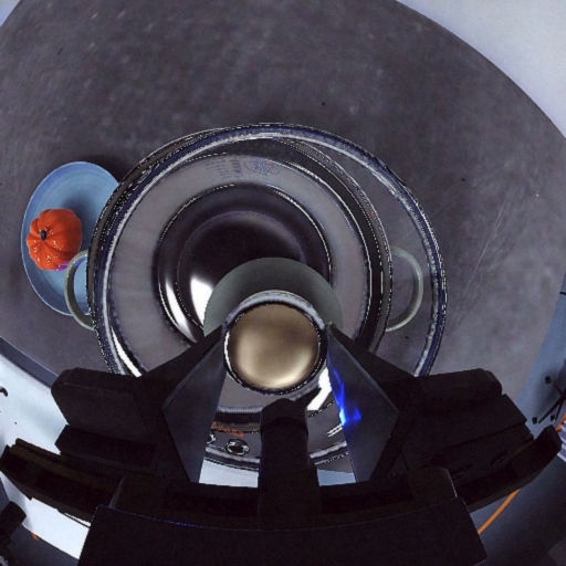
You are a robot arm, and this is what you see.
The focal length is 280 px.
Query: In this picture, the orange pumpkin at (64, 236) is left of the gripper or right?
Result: Left
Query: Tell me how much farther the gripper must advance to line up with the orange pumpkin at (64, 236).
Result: 5.9in
